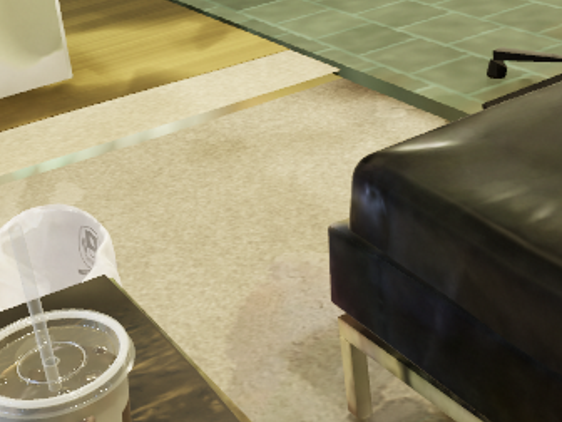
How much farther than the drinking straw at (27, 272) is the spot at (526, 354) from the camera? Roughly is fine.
approx. 47 centimetres

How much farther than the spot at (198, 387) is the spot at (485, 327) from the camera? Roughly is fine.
approx. 26 centimetres

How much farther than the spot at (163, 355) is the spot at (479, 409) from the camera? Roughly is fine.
approx. 27 centimetres

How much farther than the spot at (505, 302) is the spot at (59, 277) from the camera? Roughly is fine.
approx. 32 centimetres

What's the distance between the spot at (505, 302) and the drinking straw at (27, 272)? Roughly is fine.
approx. 60 centimetres

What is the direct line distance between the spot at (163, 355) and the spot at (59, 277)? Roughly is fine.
approx. 54 centimetres

